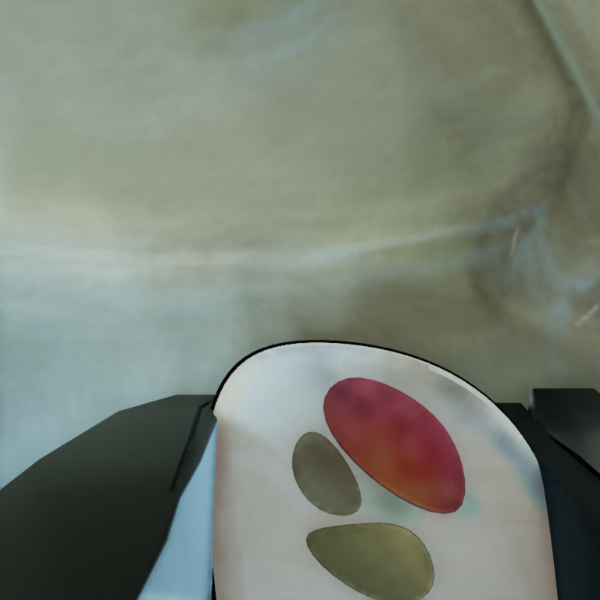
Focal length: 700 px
[request] the depth at the surface at column 84, row 41? Answer in centimeters. A rough figure will do. Just the number.
[reply] 8
[request] what is distance of the surface at column 279, row 498 to the camera
Answer in centimeters. A rough figure will do. Just the number.
[reply] 6
[request] The surface at column 298, row 457 or the surface at column 558, row 110: which one is farther away from the camera?
[reply] surface at column 558, row 110
